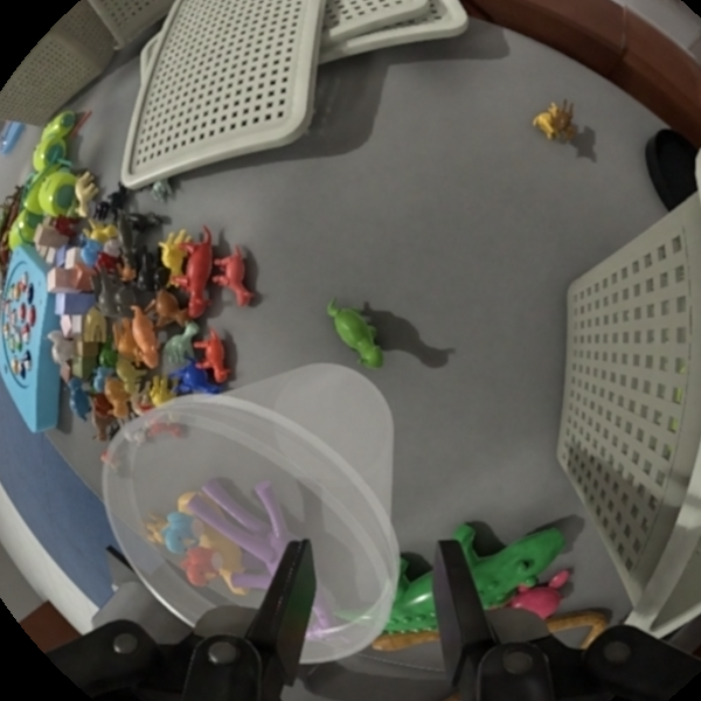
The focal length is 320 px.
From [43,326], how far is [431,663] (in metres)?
0.517

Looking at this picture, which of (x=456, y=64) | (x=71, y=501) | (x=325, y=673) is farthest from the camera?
(x=71, y=501)

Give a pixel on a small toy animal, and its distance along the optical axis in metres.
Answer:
(167,300), 0.198 metres

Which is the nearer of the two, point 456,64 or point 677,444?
point 677,444

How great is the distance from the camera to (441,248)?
178mm

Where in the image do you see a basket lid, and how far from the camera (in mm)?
(311, 5), 133 mm

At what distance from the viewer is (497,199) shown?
16.9cm

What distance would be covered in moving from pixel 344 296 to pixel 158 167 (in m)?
0.183

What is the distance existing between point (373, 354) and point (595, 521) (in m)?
0.147

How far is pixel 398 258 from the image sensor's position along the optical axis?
0.600 feet

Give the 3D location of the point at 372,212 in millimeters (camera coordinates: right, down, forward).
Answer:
(12, -86, 183)

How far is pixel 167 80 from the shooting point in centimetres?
17.4

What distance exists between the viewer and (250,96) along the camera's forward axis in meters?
0.163

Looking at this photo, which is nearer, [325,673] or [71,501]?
[325,673]

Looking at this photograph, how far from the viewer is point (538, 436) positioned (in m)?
0.176

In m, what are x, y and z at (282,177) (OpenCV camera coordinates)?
(-0.049, -0.118, 0.191)

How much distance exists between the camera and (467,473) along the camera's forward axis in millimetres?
186

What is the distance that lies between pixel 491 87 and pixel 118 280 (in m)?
0.336

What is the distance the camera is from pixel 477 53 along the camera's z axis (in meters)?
0.157
